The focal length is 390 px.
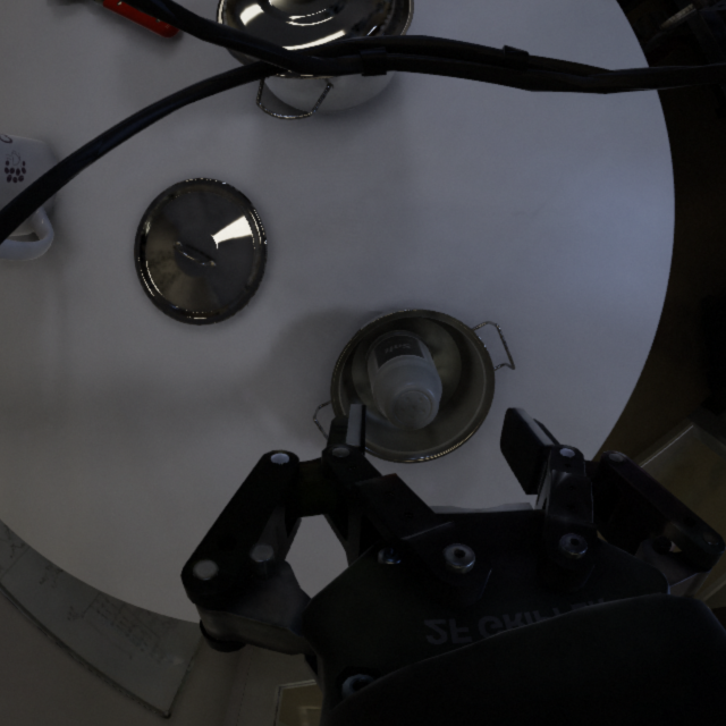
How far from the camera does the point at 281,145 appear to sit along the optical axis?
217 mm

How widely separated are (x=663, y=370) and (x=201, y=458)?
1400 mm

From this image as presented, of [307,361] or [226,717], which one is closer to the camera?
[307,361]

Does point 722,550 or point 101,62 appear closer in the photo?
point 722,550

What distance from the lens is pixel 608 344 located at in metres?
0.26

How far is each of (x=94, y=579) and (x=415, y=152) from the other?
56.6cm

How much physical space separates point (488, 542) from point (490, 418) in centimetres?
20.7

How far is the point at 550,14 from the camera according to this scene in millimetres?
179

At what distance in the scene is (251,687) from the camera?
3.677ft

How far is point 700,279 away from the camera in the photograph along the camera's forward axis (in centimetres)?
96.3

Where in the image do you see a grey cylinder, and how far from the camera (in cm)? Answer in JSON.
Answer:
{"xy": [399, 398], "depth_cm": 19.1}

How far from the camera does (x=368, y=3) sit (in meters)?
0.12

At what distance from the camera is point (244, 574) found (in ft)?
0.23

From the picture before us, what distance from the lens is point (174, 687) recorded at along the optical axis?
36.08 inches

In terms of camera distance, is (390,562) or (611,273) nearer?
(390,562)

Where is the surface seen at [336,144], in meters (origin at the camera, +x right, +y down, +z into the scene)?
(-0.016, -0.137, 0.217)

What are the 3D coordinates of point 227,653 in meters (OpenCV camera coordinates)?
(-0.561, 1.245, 1.262)

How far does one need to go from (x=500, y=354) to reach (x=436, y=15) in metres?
0.24

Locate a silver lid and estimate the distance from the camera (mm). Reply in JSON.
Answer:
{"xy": [194, 253], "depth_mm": 234}
